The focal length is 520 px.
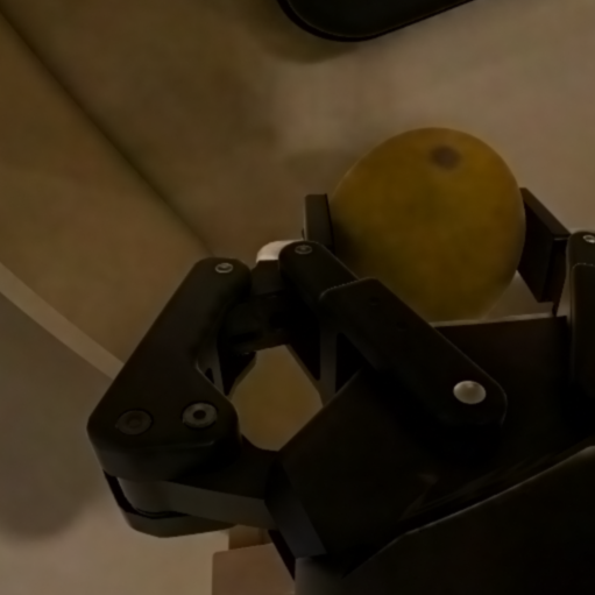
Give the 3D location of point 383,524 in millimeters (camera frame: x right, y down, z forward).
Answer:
(11, 30, 62)

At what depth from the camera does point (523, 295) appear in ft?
0.953

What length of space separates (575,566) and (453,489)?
0.033 metres

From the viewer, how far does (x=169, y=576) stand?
32.7 centimetres

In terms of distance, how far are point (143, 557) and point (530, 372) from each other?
0.320 m

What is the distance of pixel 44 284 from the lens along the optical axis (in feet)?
0.476

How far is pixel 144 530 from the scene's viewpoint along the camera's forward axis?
0.085 meters

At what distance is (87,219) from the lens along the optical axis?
0.571 feet

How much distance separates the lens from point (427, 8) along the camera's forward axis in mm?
134

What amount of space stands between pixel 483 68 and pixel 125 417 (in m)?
0.186

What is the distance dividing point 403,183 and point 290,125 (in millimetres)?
94

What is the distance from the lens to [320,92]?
19.1 cm

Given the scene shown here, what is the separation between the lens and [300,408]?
0.886 ft

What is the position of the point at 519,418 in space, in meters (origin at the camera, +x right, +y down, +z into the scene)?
(0.034, 0.020, 0.074)

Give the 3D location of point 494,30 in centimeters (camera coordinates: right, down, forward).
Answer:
(7.9, -10.1, 17.3)

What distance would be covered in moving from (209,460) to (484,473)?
0.040 m

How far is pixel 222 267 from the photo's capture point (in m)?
0.114
